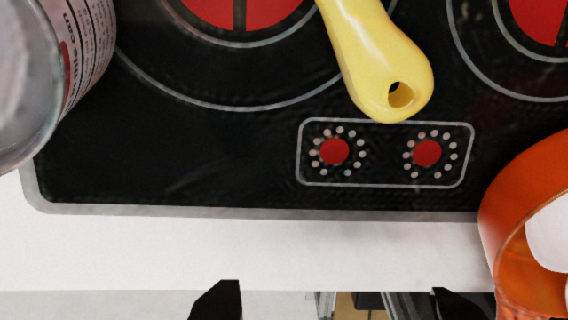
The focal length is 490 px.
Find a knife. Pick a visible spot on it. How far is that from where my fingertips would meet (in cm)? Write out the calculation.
Where the fingertips would meet: pixel (332, 303), depth ≈ 14.4 cm
Knife: pixel (368, 48), depth ≈ 15.2 cm
Forward = object depth - fingertip depth = 15.2 - 14.4 = 0.8 cm
Right of the fingertips ≈ 1.2 cm
Down from the fingertips ≈ -7.7 cm
Total distance = √(forward² + right² + down²) = √(0.8² + 1.2² + (-7.7)²) = 7.8 cm
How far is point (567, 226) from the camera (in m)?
0.194
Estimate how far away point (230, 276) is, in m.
0.221
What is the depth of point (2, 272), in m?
0.213
